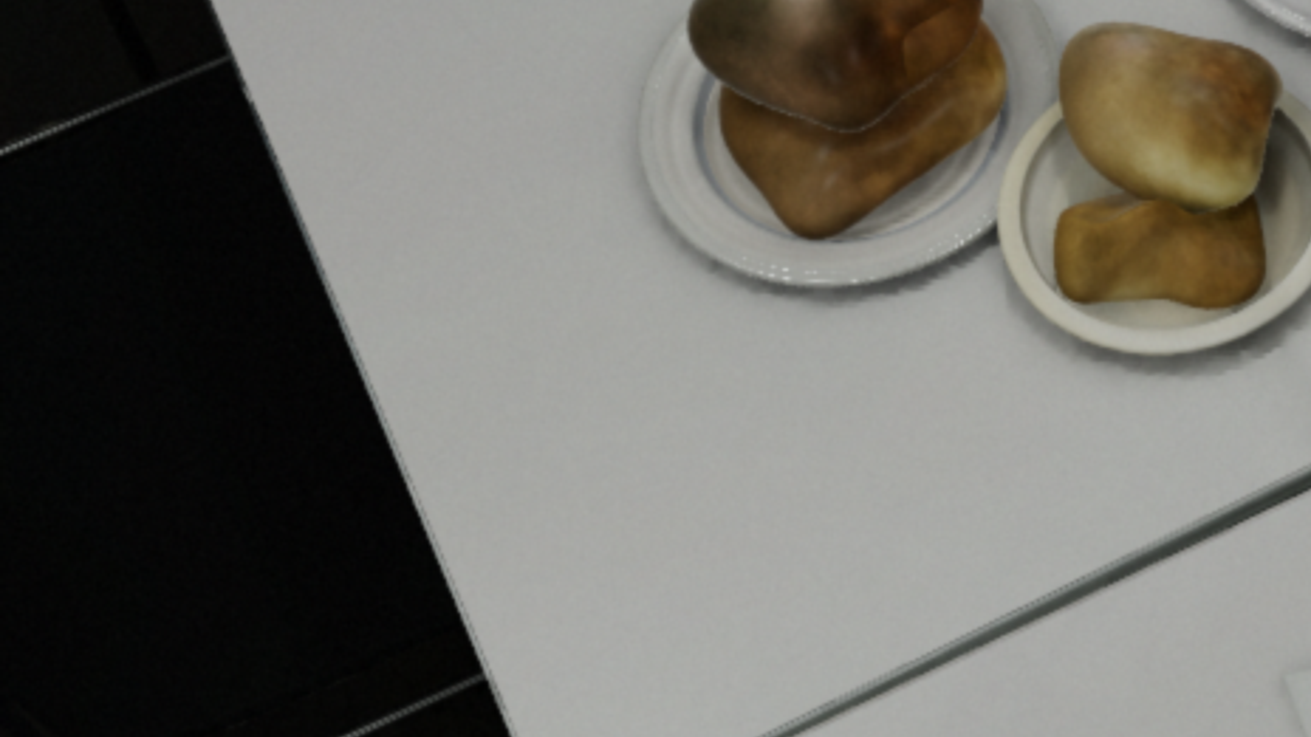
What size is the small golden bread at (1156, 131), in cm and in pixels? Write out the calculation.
Physical size ~ 7.1 cm
Edge pixels: (1138, 199), (1183, 34)
Apparent size = sqrt((1183 - 1138)**2 + (199 - 34)**2) = 171 px
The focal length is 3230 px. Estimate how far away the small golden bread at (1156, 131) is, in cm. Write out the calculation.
Distance = focal length * physical size / apparent size = 3230 * 7.1 / 171 = 134.1 cm
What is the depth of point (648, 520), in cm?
134.8
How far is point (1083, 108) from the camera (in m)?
1.344
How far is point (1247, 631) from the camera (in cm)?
128.8
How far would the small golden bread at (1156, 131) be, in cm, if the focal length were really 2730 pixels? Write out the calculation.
Distance = focal length * physical size / apparent size = 2730 * 7.1 / 171 = 113.4 cm
